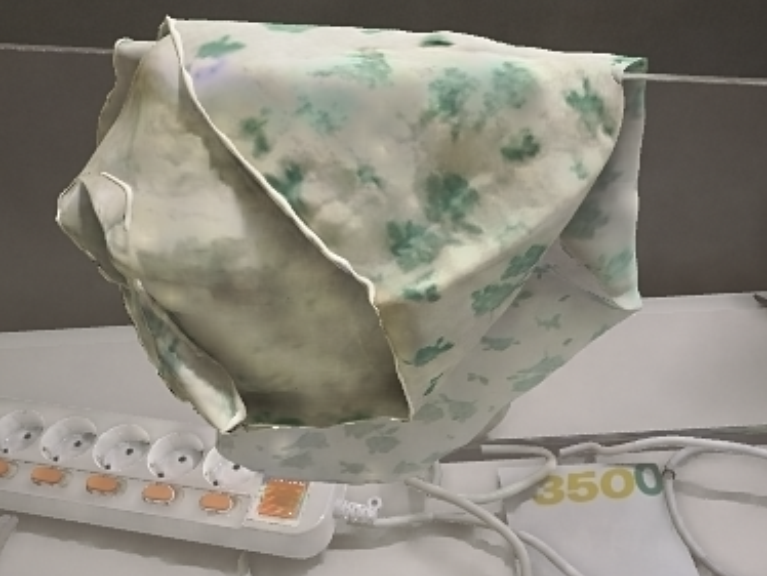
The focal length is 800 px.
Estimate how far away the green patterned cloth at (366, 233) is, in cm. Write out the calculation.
Actual span ≈ 13.2 cm
Opposite edges: (55, 218), (553, 243)
Apparent span = √((553 − 55)² + (243 − 218)²) = 499 px
Depth = focal length × actual span ÷ apparent span = 800 × 13.2 ÷ 499 = 21.2 cm
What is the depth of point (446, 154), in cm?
19.8
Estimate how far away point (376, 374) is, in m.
0.24
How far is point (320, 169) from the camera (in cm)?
19.5
